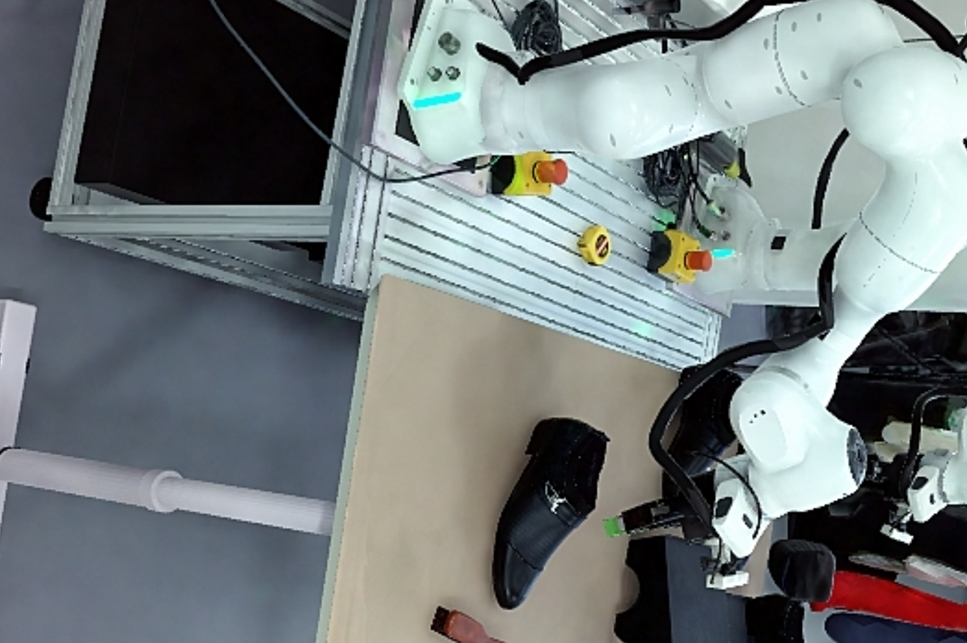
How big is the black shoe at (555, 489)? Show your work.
Physical size ≈ 27.4 cm
Edges: (510, 609), (582, 421)
Apparent size = √((582 - 510)² + (609 - 421)²) = 201 px
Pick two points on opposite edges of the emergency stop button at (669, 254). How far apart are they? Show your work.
Physical size ≈ 9.9 cm
Edges: (650, 240), (694, 273)
Apparent size = √((694 - 650)² + (273 - 240)²) = 55 px
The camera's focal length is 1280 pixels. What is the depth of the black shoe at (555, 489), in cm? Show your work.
Depth = focal length × physical size / apparent size = 1280 × 27.4 / 201 = 174.5 cm
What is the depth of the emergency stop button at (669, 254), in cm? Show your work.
Depth = focal length × physical size / apparent size = 1280 × 9.9 / 55 = 230.4 cm
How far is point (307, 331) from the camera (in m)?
2.63
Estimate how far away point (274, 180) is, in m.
2.21
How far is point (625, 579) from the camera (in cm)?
203.8
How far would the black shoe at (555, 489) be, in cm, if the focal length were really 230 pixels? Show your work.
Depth = focal length × physical size / apparent size = 230 × 27.4 / 201 = 31.4 cm
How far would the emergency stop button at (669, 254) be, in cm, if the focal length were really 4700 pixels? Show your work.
Depth = focal length × physical size / apparent size = 4700 × 9.9 / 55 = 846.0 cm
